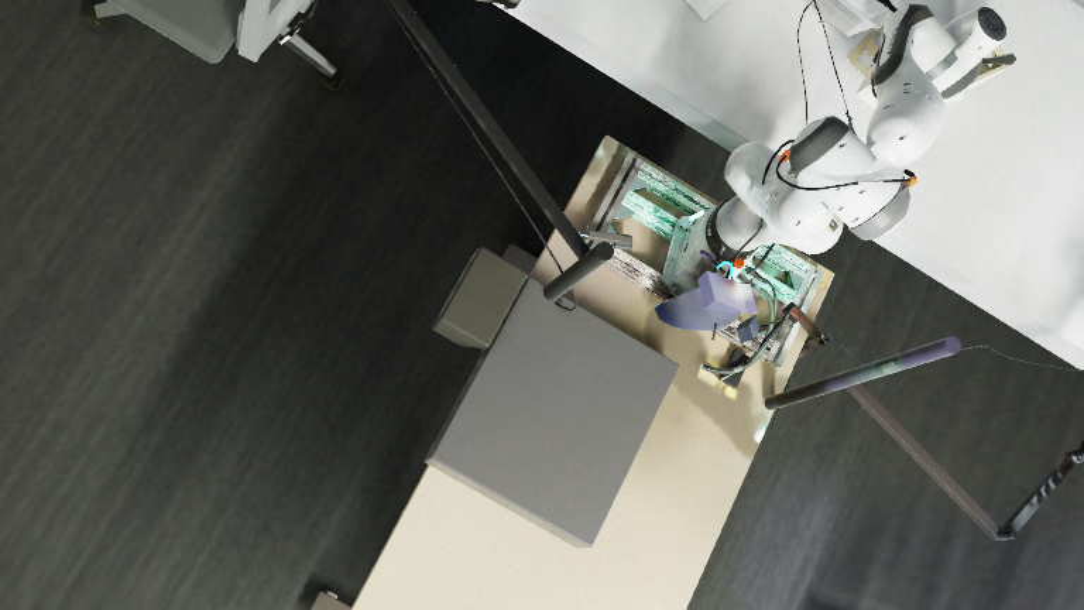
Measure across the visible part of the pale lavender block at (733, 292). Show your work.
Actual size ≈ 10.4 cm
Opposite edges: (700, 289), (753, 295)
Size in the image = √((753 − 700)² + (295 − 289)²) = 53 px
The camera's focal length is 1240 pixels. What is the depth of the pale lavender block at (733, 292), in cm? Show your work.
Depth = focal length × actual size / size in the image = 1240 × 10.4 / 53 = 243.3 cm
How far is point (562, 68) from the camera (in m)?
3.73
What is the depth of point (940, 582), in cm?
372.5
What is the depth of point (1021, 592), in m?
3.79
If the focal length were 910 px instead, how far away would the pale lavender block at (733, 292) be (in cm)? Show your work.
Depth = focal length × actual size / size in the image = 910 × 10.4 / 53 = 178.6 cm
